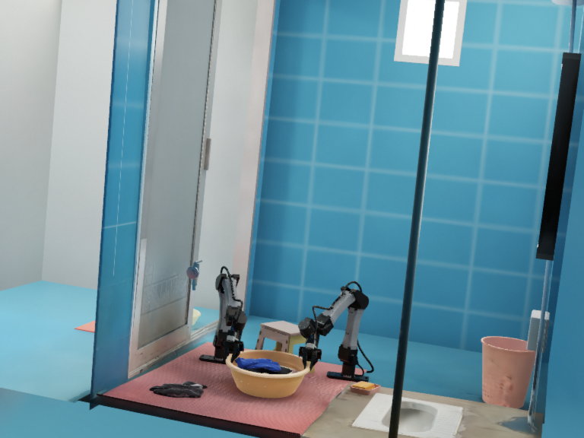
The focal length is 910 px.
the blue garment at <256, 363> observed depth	3.98 m
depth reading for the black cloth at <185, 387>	3.90 m
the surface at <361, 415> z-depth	3.70 m
